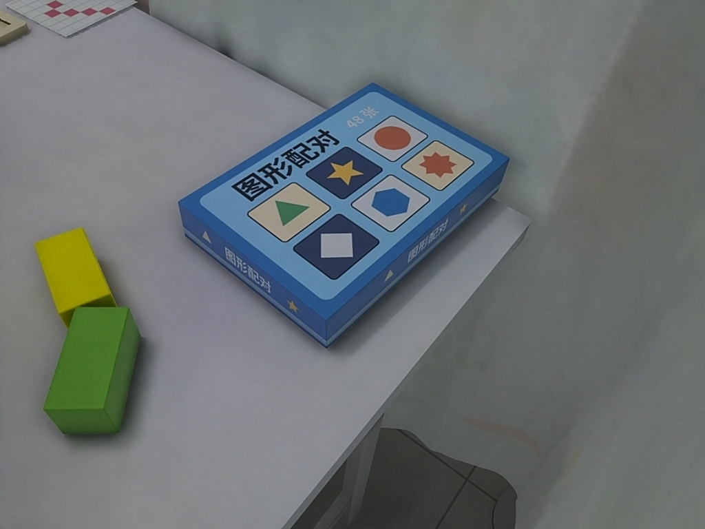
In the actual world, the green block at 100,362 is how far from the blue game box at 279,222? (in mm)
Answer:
130 millimeters.
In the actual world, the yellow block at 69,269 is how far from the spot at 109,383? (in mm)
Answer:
82 millimeters.
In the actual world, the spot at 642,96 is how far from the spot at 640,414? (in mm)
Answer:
218 millimeters.
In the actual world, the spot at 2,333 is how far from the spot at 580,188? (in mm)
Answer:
386 millimeters.
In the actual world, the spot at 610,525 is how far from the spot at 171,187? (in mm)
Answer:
357 millimeters.
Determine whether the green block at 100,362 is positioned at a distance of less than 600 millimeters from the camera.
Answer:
Yes.
